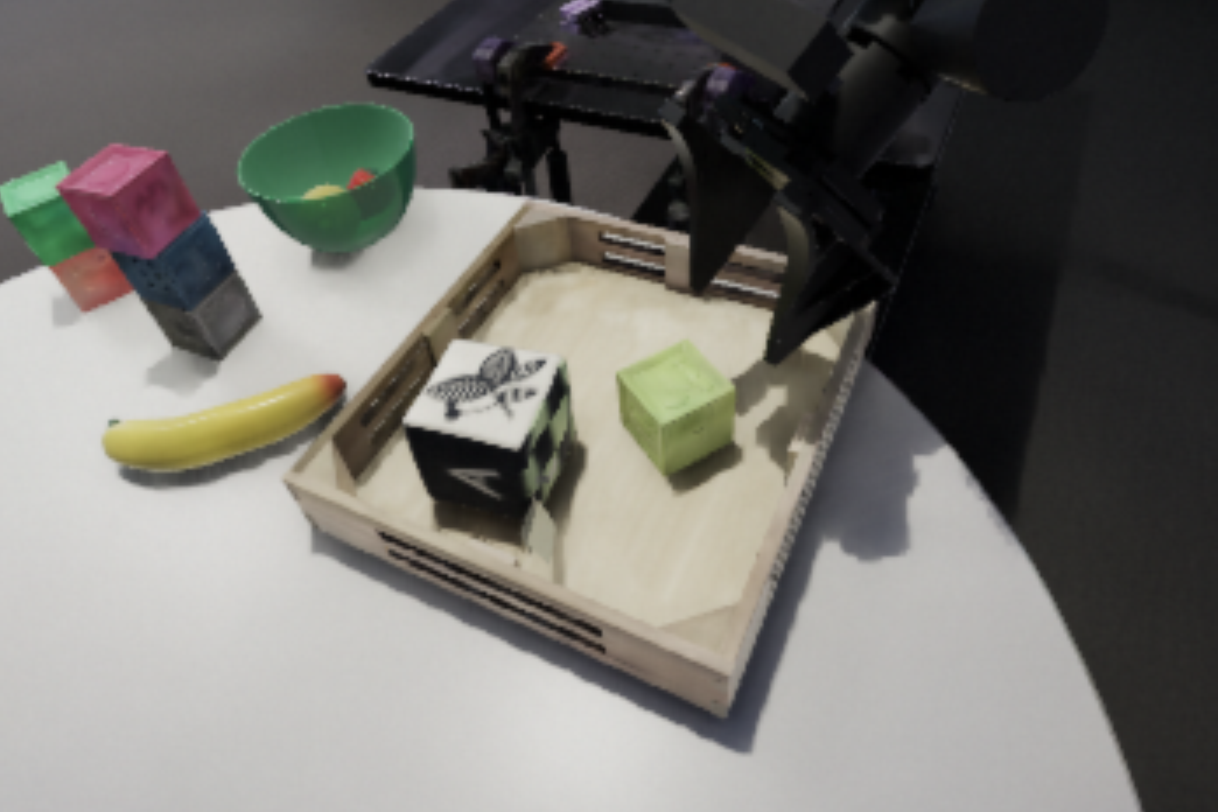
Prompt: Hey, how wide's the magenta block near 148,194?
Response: 7.9 centimeters

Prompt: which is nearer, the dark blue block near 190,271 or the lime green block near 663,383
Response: The nearer one is the lime green block.

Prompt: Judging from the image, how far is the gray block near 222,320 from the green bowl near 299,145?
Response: Roughly 20.2 centimeters.

